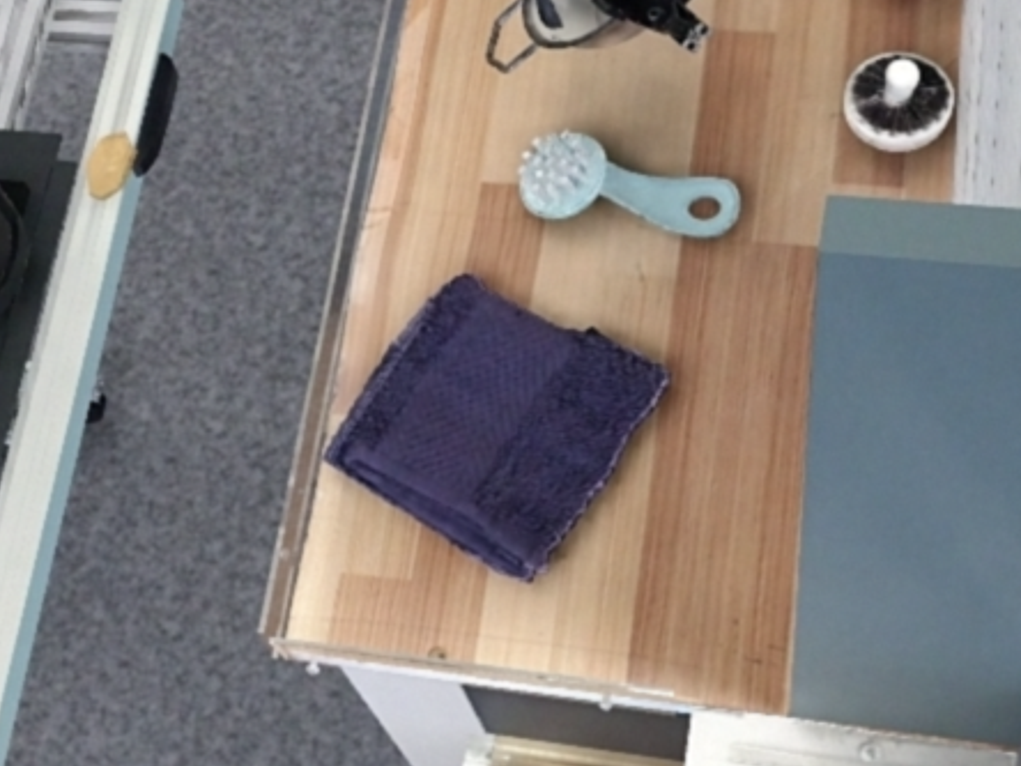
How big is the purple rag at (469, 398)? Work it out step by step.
Actual span ≈ 11.2 cm
Endpoints: (388, 346), (604, 486)
Span in the image = √((604 - 388)² + (486 - 346)²) = 257 px
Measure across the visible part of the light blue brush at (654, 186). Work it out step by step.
Actual span ≈ 9.6 cm
Endpoints: (517, 169), (740, 198)
Span in the image = √((740 - 517)² + (198 - 169)²) = 225 px
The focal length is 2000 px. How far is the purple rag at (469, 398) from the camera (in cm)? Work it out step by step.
Distance from the camera = focal length · actual span / span in the image = 2000 · 11.2 / 257 = 87.2 cm
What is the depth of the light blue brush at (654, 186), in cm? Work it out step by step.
Distance from the camera = focal length · actual span / span in the image = 2000 · 9.6 / 225 = 85.3 cm
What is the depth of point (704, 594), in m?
0.798
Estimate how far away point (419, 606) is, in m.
0.819
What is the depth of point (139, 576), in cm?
149.6
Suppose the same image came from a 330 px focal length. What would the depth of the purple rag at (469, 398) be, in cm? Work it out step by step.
Distance from the camera = focal length · actual span / span in the image = 330 · 11.2 / 257 = 14.4 cm
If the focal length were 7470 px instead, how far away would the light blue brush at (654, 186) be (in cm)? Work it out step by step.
Distance from the camera = focal length · actual span / span in the image = 7470 · 9.6 / 225 = 318.7 cm
